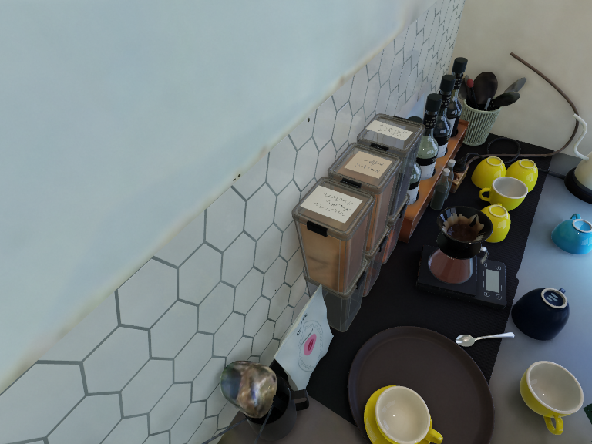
1. How far is the white coffee bag near x=310, y=338 from me, looking through this camera, in inches?
The white coffee bag near x=310, y=338 has a depth from the camera of 26.5 inches.
2. How far is the yellow cup near x=404, y=425 from me, looking through this camera, in inches?
The yellow cup near x=404, y=425 has a depth from the camera of 25.6 inches.
3. How far is the navy cup near x=533, y=311 from me, looking through this camera, in inches?
The navy cup near x=533, y=311 has a depth from the camera of 28.4 inches.
4. How far is point x=580, y=165 from me, looking through this camera, in inches?
Point x=580, y=165 has a depth from the camera of 39.8 inches.
5. How far is point x=363, y=327 from me, looking through this camera, in inches?
Point x=363, y=327 has a depth from the camera of 31.8 inches.
